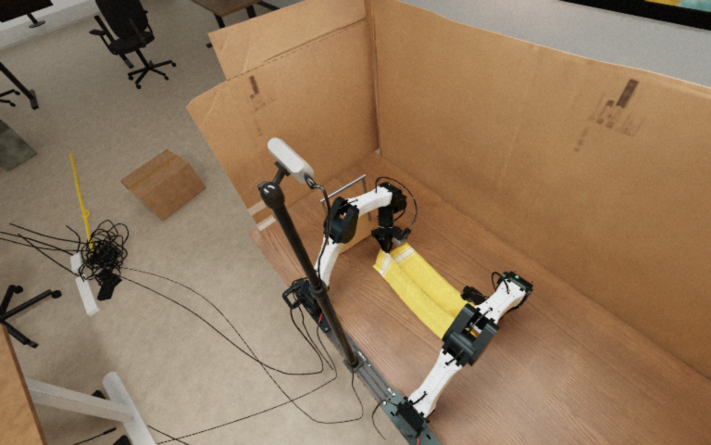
Please compute the straight-line distance between the spot at (411, 269) and the spot at (301, 3). Use centimeters. Leave out the unit.
Answer: 105.4
what depth is the spot at (356, 51) at
Use centimeters. Leave out the unit.
Answer: 140.5
How far away does the spot at (658, 408) sit from the point where this was shot? Use centimeters. Leave out the unit.
Answer: 96.2
How far is the spot at (621, 227) from me, looking through this camera? Use centimeters. Leave out the unit.
Answer: 95.2
What depth would a depth sensor at the camera report for the spot at (393, 273)? Use centimeters. Leave out the unit.
Answer: 130.2
